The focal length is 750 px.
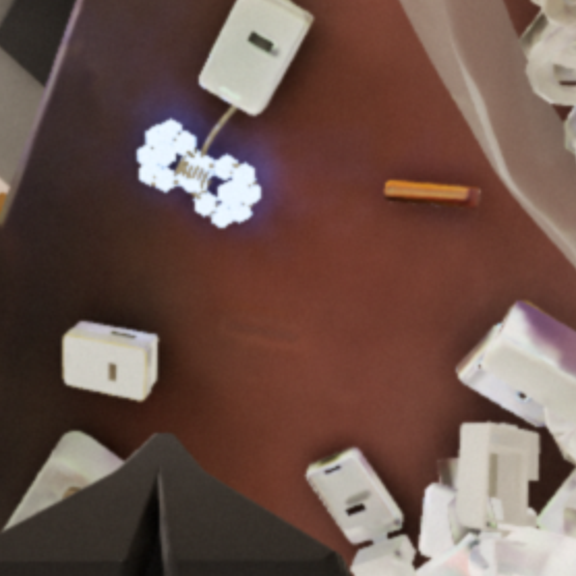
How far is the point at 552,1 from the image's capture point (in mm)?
140

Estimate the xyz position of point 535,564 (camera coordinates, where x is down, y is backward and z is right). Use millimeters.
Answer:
(67, -196, 59)

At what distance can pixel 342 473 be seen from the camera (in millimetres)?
237

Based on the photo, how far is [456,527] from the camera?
0.210 metres

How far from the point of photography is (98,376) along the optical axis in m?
0.232

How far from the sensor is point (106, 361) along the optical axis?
0.752 feet

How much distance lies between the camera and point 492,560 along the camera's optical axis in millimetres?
197

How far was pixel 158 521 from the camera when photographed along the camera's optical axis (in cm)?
11.8

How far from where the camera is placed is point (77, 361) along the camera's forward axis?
0.759 feet
